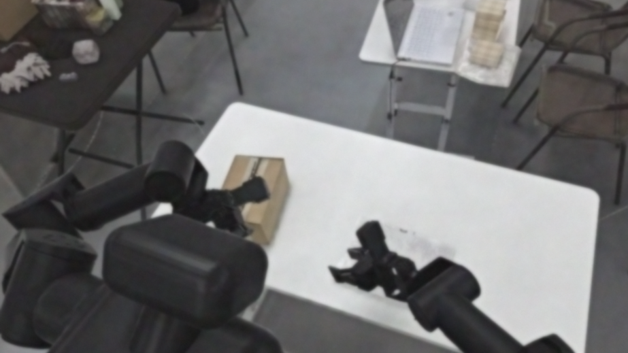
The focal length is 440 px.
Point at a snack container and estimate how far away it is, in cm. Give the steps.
Position in the image: (52, 9)
Endpoints: (37, 9), (93, 9)
Apparent size = 93 - 37 = 56 px
Physical size ≈ 22.2 cm
Depth = focal length * physical size / apparent size = 440 * 22.2 / 56 = 174.4 cm
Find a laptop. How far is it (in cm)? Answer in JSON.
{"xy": [432, 42], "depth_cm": 178.1}
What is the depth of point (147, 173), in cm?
79.7
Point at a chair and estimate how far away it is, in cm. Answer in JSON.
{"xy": [614, 105], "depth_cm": 167.0}
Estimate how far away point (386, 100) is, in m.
2.609
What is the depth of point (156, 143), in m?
2.512
